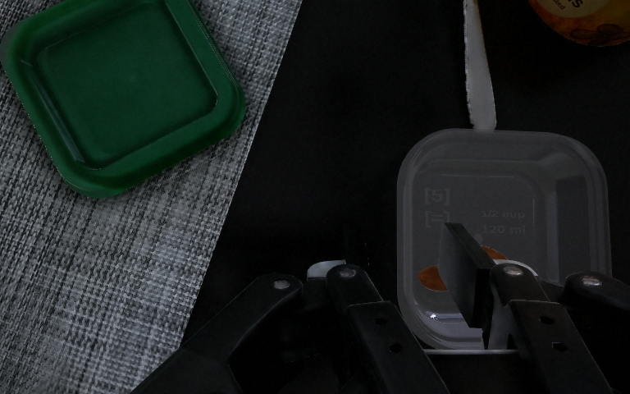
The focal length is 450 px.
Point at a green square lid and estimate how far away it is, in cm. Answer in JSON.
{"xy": [107, 82], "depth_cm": 20.2}
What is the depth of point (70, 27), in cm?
20.4
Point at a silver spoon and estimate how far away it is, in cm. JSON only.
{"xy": [483, 94], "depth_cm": 22.0}
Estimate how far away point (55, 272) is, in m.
0.195
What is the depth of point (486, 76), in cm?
22.0
